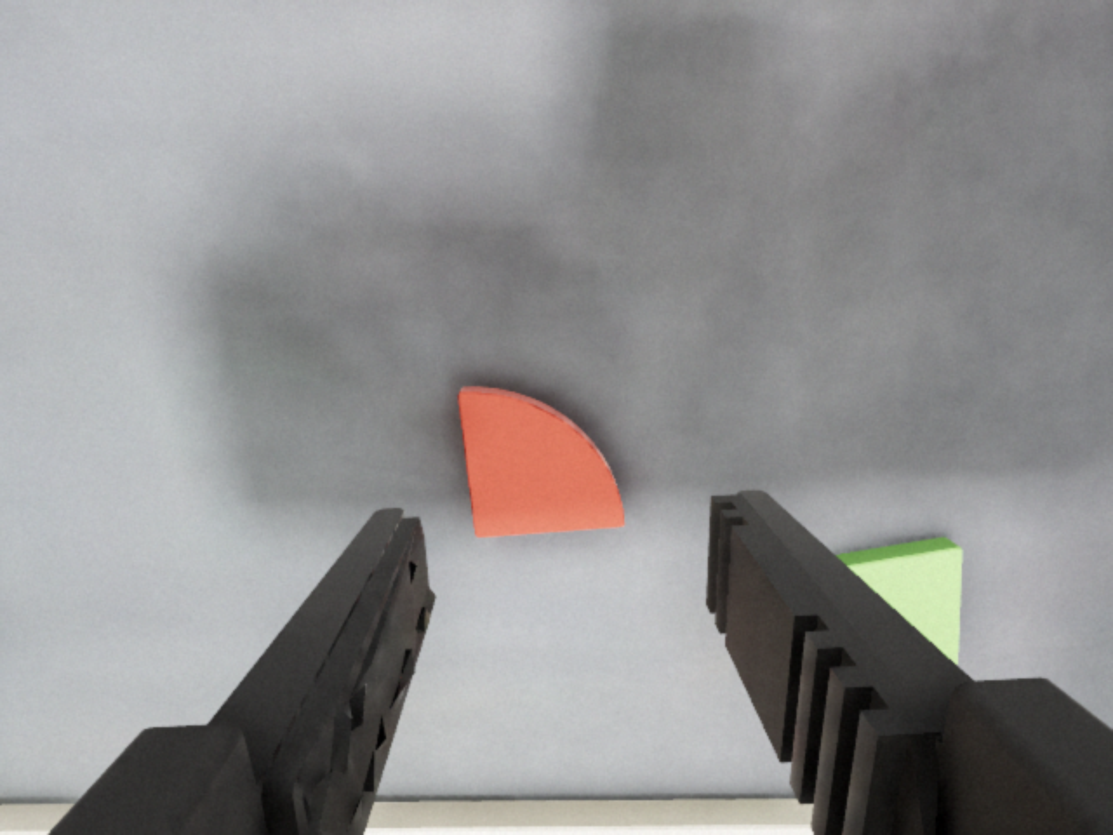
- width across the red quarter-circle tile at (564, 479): 2.3 centimetres.
